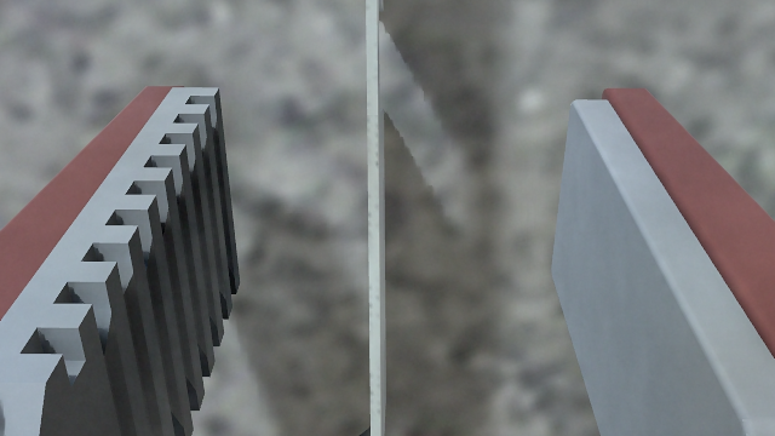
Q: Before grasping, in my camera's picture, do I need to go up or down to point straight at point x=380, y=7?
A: Up.
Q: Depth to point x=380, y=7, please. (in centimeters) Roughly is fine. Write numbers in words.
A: Eight centimetres.
